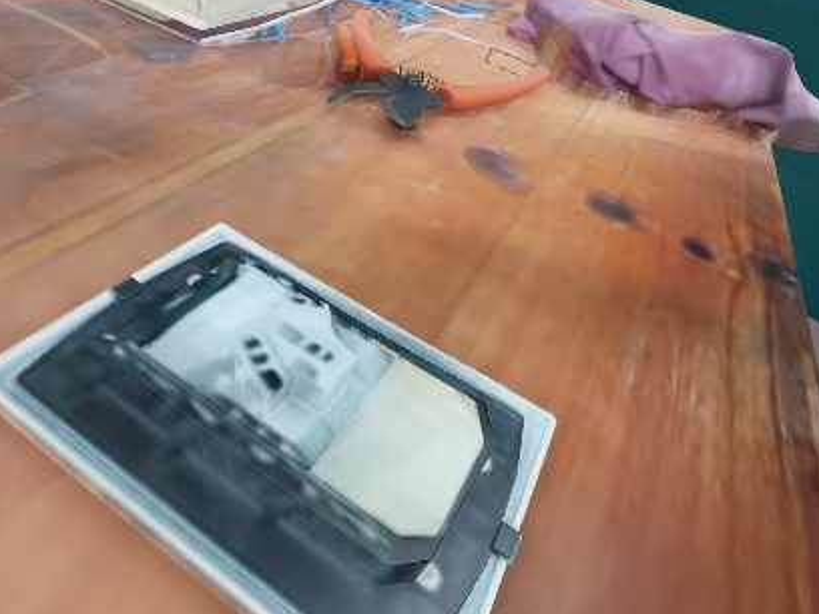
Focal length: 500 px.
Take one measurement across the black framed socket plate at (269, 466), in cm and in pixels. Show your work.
True span ~ 12.4 cm
Opposite edges: (51, 323), (499, 584)
Span in the image = sqrt((499 - 51)**2 + (584 - 323)**2) = 518 px
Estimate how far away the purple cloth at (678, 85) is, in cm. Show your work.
True span ~ 6.7 cm
Opposite edges: (670, 120), (692, 32)
Span in the image = sqrt((692 - 670)**2 + (120 - 32)**2) = 91 px
Distance = focal length * true span / span in the image = 500 * 6.7 / 91 = 36.8 cm
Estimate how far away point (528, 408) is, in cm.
13.9
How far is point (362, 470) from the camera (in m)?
0.101
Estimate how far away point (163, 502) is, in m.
0.103
